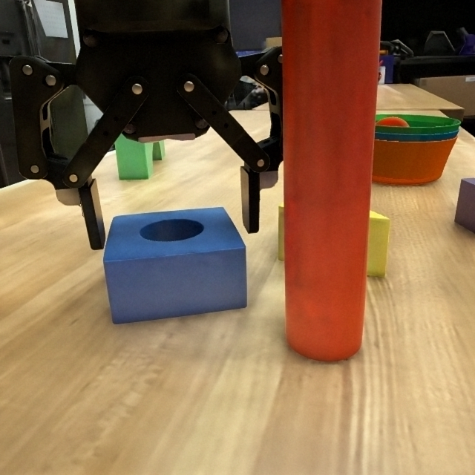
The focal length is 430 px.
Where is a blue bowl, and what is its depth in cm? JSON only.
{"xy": [428, 136], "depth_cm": 43.8}
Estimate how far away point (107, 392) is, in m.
0.183
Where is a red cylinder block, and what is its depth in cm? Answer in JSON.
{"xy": [329, 87], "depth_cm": 15.5}
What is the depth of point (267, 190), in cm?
47.1
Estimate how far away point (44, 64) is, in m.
0.203
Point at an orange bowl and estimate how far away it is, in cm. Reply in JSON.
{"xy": [433, 157], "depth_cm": 45.4}
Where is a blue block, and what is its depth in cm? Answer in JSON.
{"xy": [154, 256], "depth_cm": 22.1}
